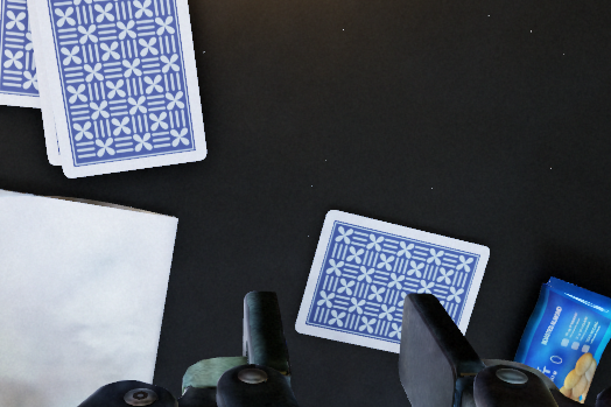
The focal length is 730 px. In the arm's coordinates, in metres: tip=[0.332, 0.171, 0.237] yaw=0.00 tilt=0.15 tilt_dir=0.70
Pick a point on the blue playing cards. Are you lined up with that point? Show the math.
Blue playing cards: pixel (111, 13)
Spot straight below the gripper: (233, 193)
Offset right in the picture ≈ -0.057 m
Offset up in the picture ≈ 0.079 m
Picture right, in the arm's axes = (cos(yaw), sin(yaw)) = (cos(0.00), sin(0.00)) = (1.000, 0.000)
Picture up, in the arm's axes = (-sin(yaw), cos(yaw)) = (0.000, 1.000)
Move = offset right × picture right + offset up × picture up = -0.057 × (1.000, 0.000) + 0.079 × (0.000, 1.000) = (-0.057, 0.079) m
Target = tip + move = (0.332, 0.171) + (-0.057, 0.079) = (0.275, 0.250) m
Distance to move = √((-0.057)² + 0.079²) = 0.097 m
Lined up (within 0.02 m)? 0.097 ≥ 0.02, so no
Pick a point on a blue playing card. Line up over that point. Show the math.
Blue playing card: pixel (351, 301)
Spot straight below the gripper: (233, 193)
Offset right in the picture ≈ 0.060 m
Offset up in the picture ≈ -0.054 m
Picture right, in the arm's axes = (cos(yaw), sin(yaw)) = (cos(0.00), sin(0.00)) = (1.000, 0.000)
Picture up, in the arm's axes = (-sin(yaw), cos(yaw)) = (0.000, 1.000)
Move = offset right × picture right + offset up × picture up = 0.060 × (1.000, 0.000) + (-0.054) × (0.000, 1.000) = (0.060, -0.054) m
Target = tip + move = (0.332, 0.171) + (0.060, -0.054) = (0.392, 0.117) m
Distance to move = √(0.060² + (-0.054)²) = 0.081 m
Lined up to begin with (within 0.02 m)? 0.081 ≥ 0.02, so no
